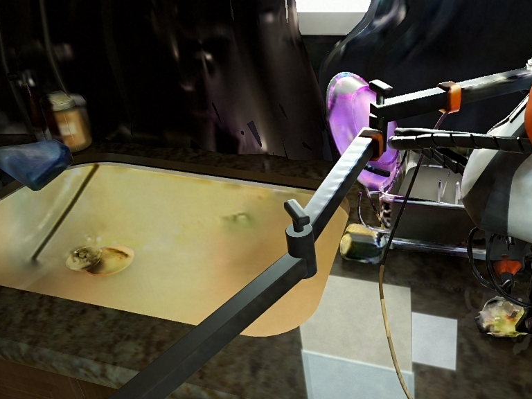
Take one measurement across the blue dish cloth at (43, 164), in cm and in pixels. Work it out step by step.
Real size: about 15.1 cm
Endpoints: (3, 170), (73, 161)
Size in pixels = sqrt((73 - 3)^2 + (170 - 161)^2) = 71 px
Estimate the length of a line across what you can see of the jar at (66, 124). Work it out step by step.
Real size: about 14.3 cm
Endpoints: (51, 92), (78, 150)
Size in pixels = sqrt((78 - 51)^2 + (150 - 92)^2) = 64 px
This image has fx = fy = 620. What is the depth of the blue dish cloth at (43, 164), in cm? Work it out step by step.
Distance = focal length * real size / size in pixels = 620 * 15.1 / 71 = 131.9 cm
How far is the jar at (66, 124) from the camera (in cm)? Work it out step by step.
Distance = focal length * real size / size in pixels = 620 * 14.3 / 64 = 138.5 cm
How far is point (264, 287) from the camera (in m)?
0.507
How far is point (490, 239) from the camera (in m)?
0.565
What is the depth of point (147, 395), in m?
0.428
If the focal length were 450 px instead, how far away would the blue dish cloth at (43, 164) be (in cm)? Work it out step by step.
Distance = focal length * real size / size in pixels = 450 * 15.1 / 71 = 95.7 cm
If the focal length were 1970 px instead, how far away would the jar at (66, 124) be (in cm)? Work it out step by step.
Distance = focal length * real size / size in pixels = 1970 * 14.3 / 64 = 440.2 cm
